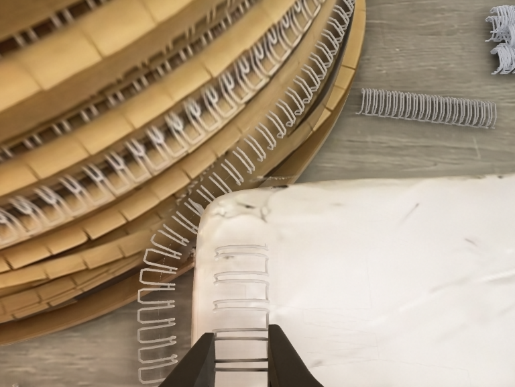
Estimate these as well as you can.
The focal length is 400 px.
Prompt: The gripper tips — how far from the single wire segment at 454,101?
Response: approximately 0.214 meters

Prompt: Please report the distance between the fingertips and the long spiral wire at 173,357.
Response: approximately 0.079 meters

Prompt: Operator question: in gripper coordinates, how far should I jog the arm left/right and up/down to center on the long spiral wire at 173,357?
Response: left by 0.034 meters, then down by 0.051 meters

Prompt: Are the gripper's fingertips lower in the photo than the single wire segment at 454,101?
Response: yes

